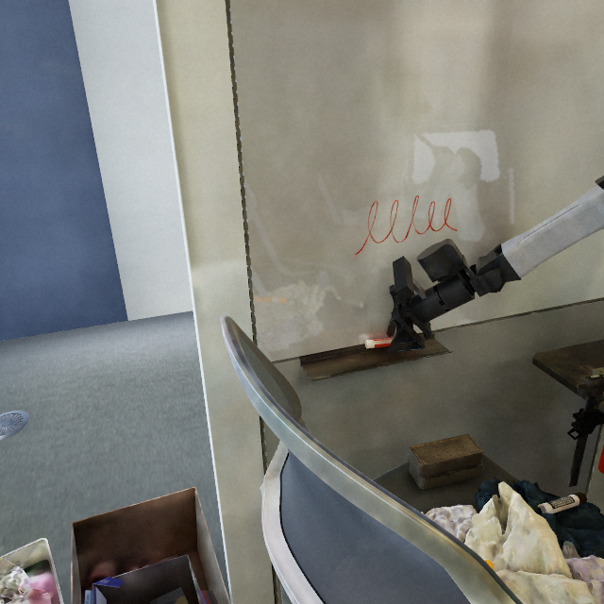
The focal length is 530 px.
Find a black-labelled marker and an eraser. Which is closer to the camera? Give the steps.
Black-labelled marker: pixel (556, 506), depth ≈ 79.3 cm
Eraser: pixel (451, 451), depth ≈ 93.8 cm
Depths: 79.3 < 93.8
Closer to the camera: black-labelled marker
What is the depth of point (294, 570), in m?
0.62
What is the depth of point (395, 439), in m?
1.24
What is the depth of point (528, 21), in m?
0.96
